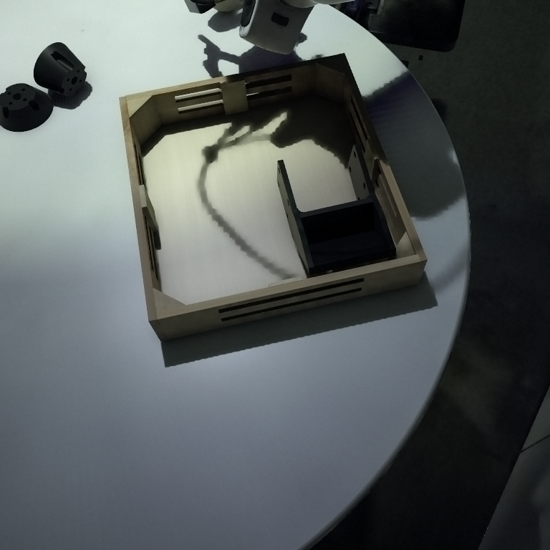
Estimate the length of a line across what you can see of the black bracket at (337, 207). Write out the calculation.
True span: about 9.9 cm
Endpoints: (288, 221), (377, 197)
Span in pixels = sqrt((377 - 288)^2 + (221 - 197)^2) = 92 px
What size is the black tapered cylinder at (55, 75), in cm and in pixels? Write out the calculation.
True span: about 5.7 cm
Endpoints: (44, 87), (75, 55)
Span in pixels = sqrt((75 - 44)^2 + (87 - 55)^2) = 45 px
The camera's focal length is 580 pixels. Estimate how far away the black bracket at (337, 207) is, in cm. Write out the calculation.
Depth = focal length * true span / span in pixels = 580 * 9.9 / 92 = 62.4 cm
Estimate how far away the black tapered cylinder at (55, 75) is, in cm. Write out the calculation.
Depth = focal length * true span / span in pixels = 580 * 5.7 / 45 = 73.5 cm
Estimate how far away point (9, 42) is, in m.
0.822
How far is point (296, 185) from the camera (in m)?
0.680
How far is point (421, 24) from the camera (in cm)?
100.8
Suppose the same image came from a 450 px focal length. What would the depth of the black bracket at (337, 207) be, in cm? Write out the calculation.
Depth = focal length * true span / span in pixels = 450 * 9.9 / 92 = 48.4 cm
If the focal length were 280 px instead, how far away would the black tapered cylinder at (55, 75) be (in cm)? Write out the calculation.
Depth = focal length * true span / span in pixels = 280 * 5.7 / 45 = 35.5 cm
